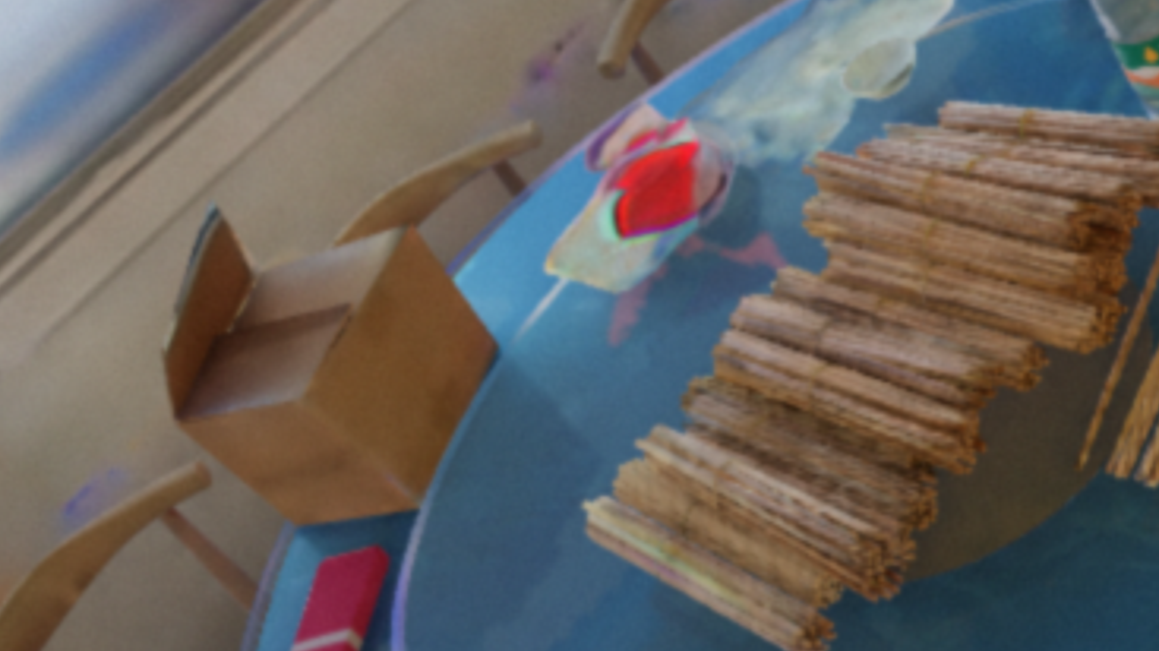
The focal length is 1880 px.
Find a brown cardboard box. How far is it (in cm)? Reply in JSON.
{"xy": [355, 425], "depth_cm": 177.1}
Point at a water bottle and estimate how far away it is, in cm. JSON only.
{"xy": [1125, 1], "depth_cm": 143.5}
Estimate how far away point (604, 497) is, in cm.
156.2
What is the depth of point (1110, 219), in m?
1.43
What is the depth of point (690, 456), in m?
1.50
